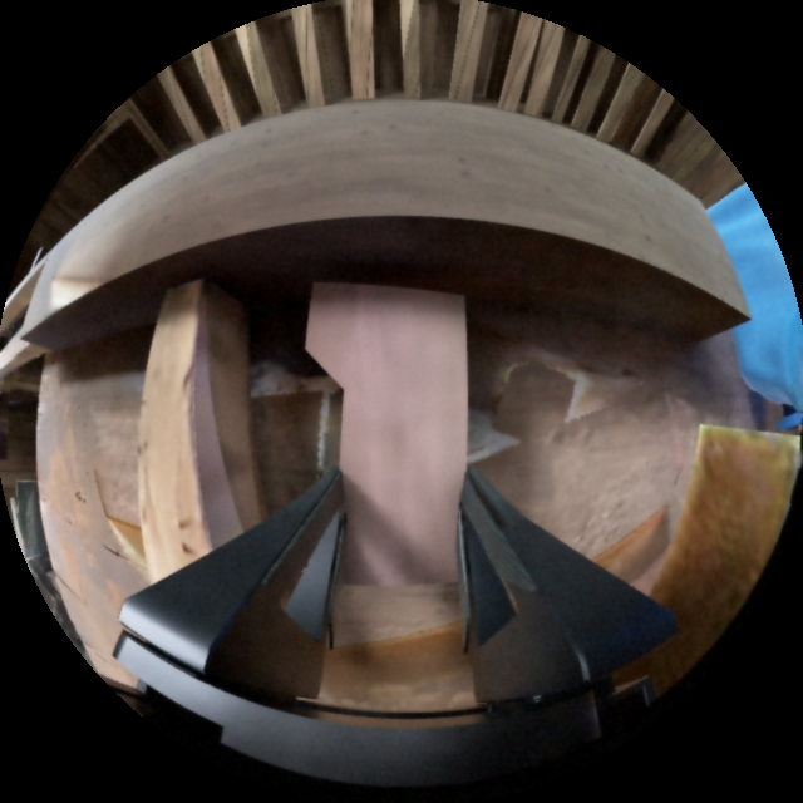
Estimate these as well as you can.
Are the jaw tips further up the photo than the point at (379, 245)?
no
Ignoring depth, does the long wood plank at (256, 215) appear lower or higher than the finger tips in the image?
higher
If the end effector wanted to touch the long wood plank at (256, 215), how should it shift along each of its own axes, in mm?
55 left, 95 up, 33 forward
